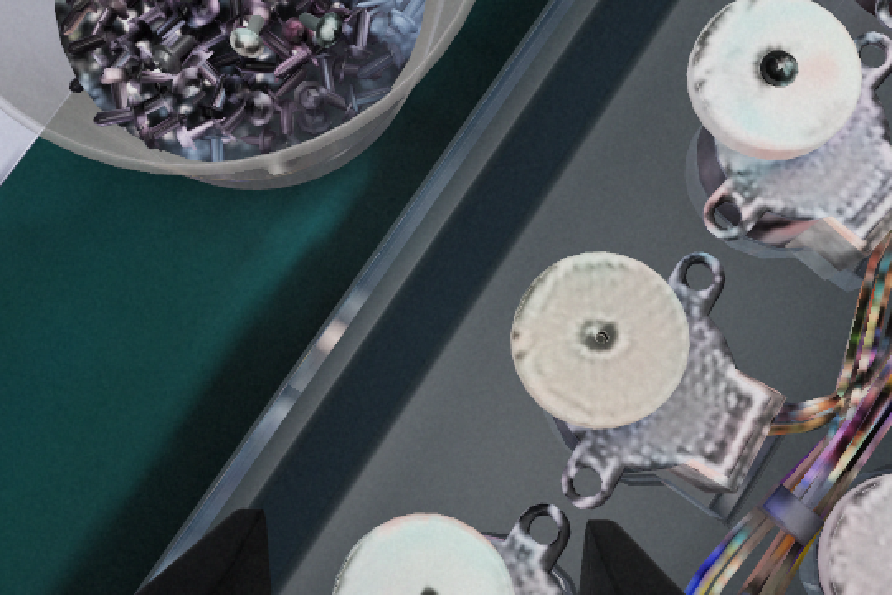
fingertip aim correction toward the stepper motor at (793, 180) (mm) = right by 48 / up by 25
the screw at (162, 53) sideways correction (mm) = left by 38
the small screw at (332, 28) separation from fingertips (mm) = 75
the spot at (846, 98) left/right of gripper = right
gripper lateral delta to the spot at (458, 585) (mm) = right by 4
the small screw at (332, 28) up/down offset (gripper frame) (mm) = up by 42
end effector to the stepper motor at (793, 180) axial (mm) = 48
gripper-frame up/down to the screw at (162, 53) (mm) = up by 39
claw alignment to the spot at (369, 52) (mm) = left by 10 / up by 38
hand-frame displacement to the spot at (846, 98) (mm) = right by 53 / up by 37 / forward by 45
